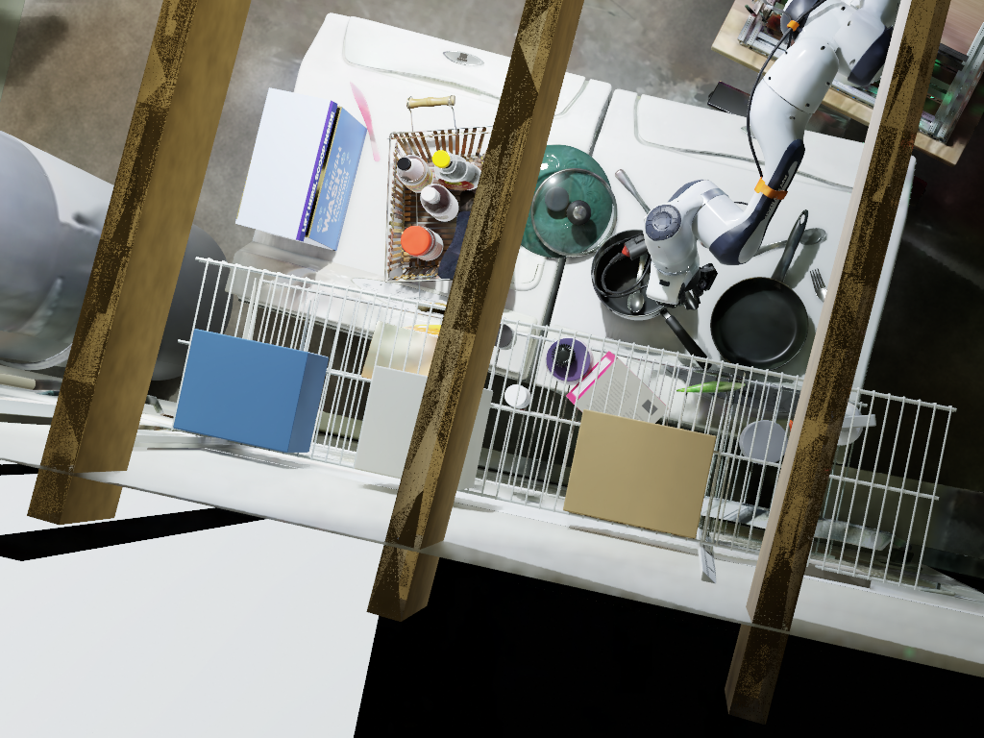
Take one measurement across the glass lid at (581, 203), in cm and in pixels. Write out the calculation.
Physical size ≈ 19.0 cm
Opposite edges: (542, 243), (605, 180)
Size in the image = √((605 - 542)² + (243 - 180)²) = 89 px
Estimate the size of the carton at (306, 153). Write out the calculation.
Physical size ≈ 29.4 cm
Opposite edges: (285, 238), (321, 98)
Size in the image = √((321 - 285)² + (238 - 98)²) = 145 px
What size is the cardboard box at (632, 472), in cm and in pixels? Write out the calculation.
Physical size ≈ 22.0 cm
Opposite edges: (572, 460), (706, 487)
Size in the image = √((706 - 572)² + (487 - 460)²) = 137 px
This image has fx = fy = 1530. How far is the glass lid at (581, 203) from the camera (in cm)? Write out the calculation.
Depth = focal length × physical size / size in the image = 1530 × 19.0 / 89 = 326.6 cm
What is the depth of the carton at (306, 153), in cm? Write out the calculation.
Depth = focal length × physical size / size in the image = 1530 × 29.4 / 145 = 310.2 cm
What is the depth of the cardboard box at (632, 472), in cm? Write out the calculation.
Depth = focal length × physical size / size in the image = 1530 × 22.0 / 137 = 245.7 cm
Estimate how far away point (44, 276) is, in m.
3.123
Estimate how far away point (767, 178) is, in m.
2.741
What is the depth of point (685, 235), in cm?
279.3
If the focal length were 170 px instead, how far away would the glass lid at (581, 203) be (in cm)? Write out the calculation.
Depth = focal length × physical size / size in the image = 170 × 19.0 / 89 = 36.3 cm
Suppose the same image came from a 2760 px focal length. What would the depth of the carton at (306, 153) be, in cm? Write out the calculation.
Depth = focal length × physical size / size in the image = 2760 × 29.4 / 145 = 559.6 cm
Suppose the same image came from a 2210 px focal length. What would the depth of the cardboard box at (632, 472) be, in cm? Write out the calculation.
Depth = focal length × physical size / size in the image = 2210 × 22.0 / 137 = 354.9 cm
